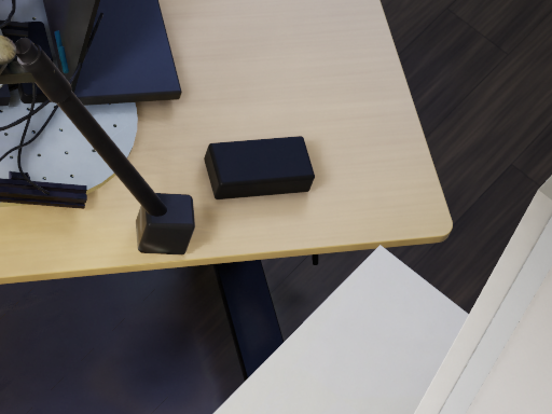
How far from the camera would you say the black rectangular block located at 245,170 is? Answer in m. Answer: 3.73 m
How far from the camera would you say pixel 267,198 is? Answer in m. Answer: 3.76 m
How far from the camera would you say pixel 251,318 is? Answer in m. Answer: 4.51 m
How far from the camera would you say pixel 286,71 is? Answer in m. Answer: 3.90 m
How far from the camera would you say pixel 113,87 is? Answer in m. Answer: 3.77 m
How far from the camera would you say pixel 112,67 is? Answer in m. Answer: 3.79 m
